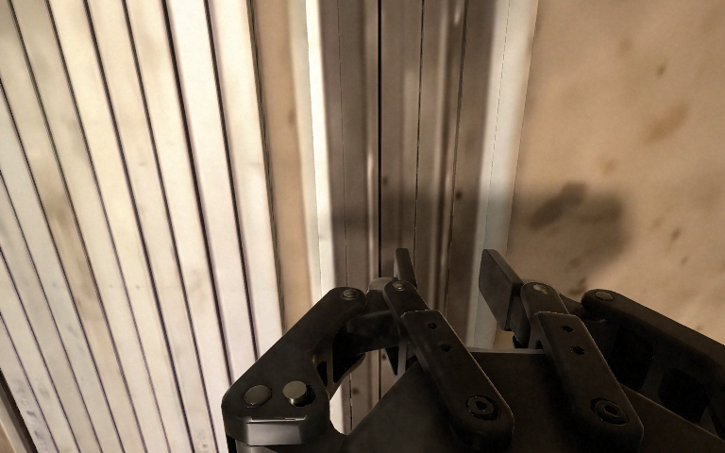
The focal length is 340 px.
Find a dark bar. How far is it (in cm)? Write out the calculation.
Location: (358, 201)
Edges: (342, 147), (378, 147)
Apparent size = 378 - 342 = 36 px
Physical size ≈ 2.2 cm
Depth = focal length · physical size / apparent size = 340 · 2.2 / 36 = 20.8 cm
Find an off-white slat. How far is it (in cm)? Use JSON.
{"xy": [33, 421], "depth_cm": 30.4}
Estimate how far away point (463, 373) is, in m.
0.077
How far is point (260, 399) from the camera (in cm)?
7.4
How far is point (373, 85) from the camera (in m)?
0.197
